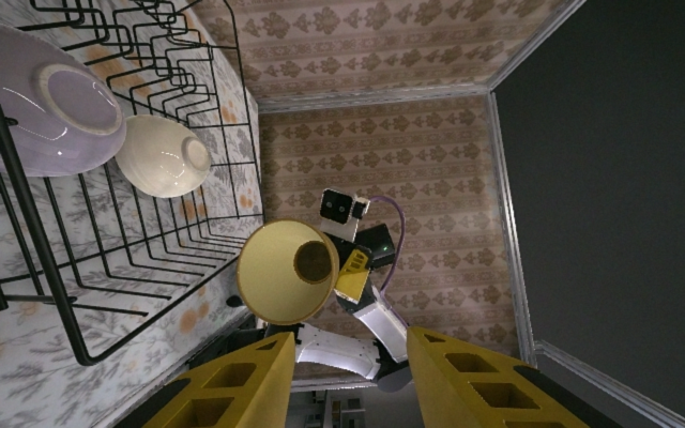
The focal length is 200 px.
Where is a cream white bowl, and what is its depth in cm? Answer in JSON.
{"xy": [166, 173], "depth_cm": 26.0}
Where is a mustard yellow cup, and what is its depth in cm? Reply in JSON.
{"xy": [275, 269], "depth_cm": 19.0}
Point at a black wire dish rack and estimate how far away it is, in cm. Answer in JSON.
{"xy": [25, 194], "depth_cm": 11.3}
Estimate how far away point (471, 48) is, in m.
0.640
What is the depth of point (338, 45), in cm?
59.8
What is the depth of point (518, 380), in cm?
4.9
